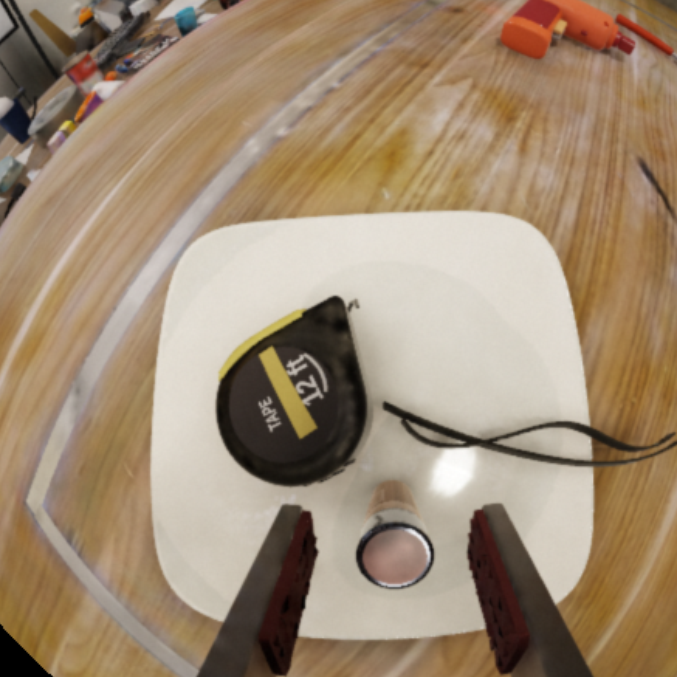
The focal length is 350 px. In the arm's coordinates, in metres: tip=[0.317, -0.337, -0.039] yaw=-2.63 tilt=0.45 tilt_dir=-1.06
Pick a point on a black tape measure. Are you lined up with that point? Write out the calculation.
Black tape measure: at (295, 431)
Going straight down, the gripper lands at: (391, 497)
Gap right in the picture ≈ -0.035 m
Gap up in the picture ≈ 0.026 m
Picture right, in the arm's axes = (cos(yaw), sin(yaw)) = (cos(-2.63), sin(-2.63)) = (-0.872, -0.490)
Picture up, in the arm's axes = (-sin(yaw), cos(yaw)) = (0.490, -0.872)
Move = gap right * picture right + gap up * picture up = -0.035 * (-0.872, -0.490) + 0.026 * (0.490, -0.872) = (0.043, -0.006) m
New position = tip + move = (0.317, -0.337) + (0.043, -0.006) = (0.360, -0.343) m
Length of the move = sqrt(0.043^2 + (-0.006)^2) = 0.043 m
Lined up (within 0.02 m)? 0.043 >= 0.02, so no
